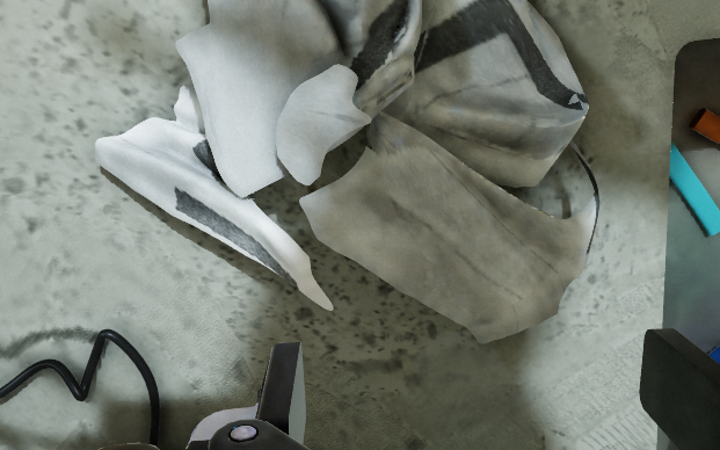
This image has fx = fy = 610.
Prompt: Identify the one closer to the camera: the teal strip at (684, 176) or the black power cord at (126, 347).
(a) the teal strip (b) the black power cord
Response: (b)

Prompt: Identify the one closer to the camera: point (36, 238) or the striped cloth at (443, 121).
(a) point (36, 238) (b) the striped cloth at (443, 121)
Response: (b)

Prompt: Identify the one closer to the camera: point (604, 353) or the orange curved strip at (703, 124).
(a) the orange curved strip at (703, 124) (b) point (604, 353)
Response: (b)

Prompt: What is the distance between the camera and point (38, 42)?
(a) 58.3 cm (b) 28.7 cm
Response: (b)

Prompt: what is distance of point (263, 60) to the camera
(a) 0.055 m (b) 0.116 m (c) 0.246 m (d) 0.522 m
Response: (c)

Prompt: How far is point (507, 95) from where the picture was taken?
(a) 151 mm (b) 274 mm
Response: (b)

